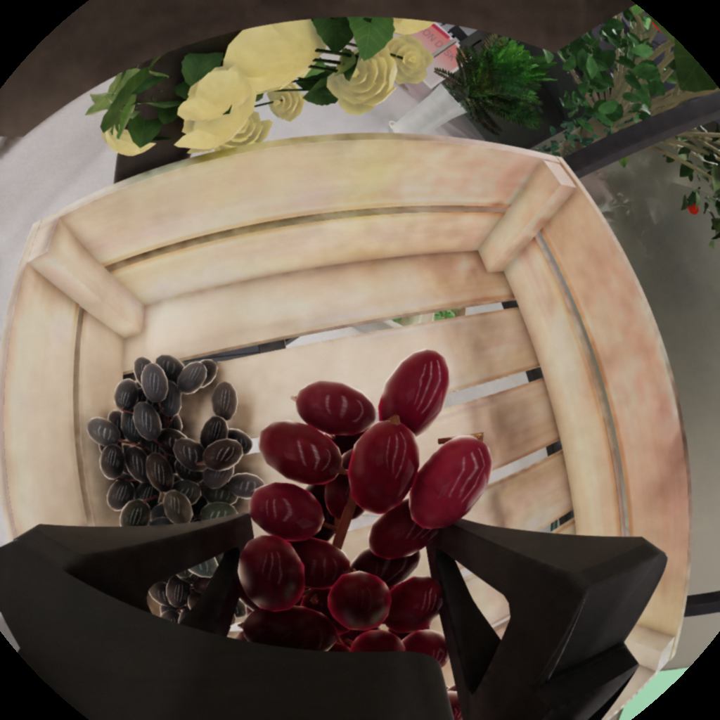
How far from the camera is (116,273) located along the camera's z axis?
0.574 feet

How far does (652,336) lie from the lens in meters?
0.136

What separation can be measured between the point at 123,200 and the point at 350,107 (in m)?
0.133

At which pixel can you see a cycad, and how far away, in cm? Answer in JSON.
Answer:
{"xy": [484, 58], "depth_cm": 97.2}

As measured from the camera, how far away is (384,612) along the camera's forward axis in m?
0.062

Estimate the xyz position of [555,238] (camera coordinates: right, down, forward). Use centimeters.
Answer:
(15.8, -9.9, 20.3)

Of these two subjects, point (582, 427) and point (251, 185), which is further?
point (582, 427)

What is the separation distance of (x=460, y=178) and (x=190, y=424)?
0.866 feet

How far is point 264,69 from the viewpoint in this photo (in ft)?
0.266

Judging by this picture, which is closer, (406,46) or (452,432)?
(406,46)

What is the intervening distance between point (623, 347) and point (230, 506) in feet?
0.940

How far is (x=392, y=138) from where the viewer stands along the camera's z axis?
0.473 feet

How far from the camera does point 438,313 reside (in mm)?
1131

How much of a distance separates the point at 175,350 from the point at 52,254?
0.418 ft

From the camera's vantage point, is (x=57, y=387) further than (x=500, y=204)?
No

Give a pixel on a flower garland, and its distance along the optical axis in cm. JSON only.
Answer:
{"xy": [292, 46], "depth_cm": 7.4}

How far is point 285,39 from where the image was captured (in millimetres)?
71

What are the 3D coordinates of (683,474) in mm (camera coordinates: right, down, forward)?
(209, 74, 112)

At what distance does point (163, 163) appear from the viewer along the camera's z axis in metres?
0.124
